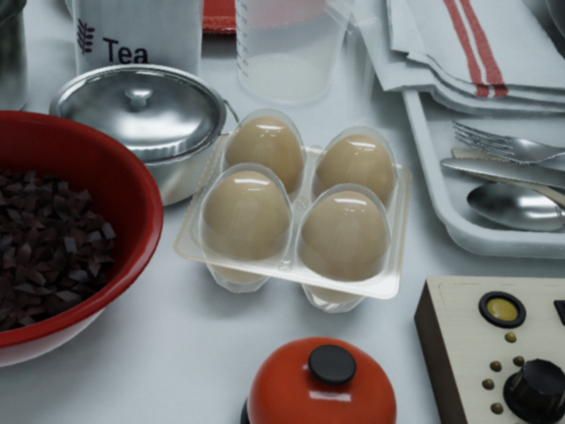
Depth reading at the spot at pixel (94, 18)? I need it in inches. Roughly is fine. -> 20 inches
how far away is the fork at (528, 153) from the camera in this shot
I need it in inches. Roughly is fine. -> 21 inches
Say which is nearer to the lens: the clear plastic cup at (297, 60) or the spot at pixel (102, 296). -> the spot at pixel (102, 296)
how far apart the spot at pixel (48, 218) and the fork at (528, 153)
I need it in inches. Roughly is fine. -> 12 inches
Compare the depth of the spot at pixel (48, 218) and the spot at pixel (166, 49). Which is farther? -> the spot at pixel (166, 49)
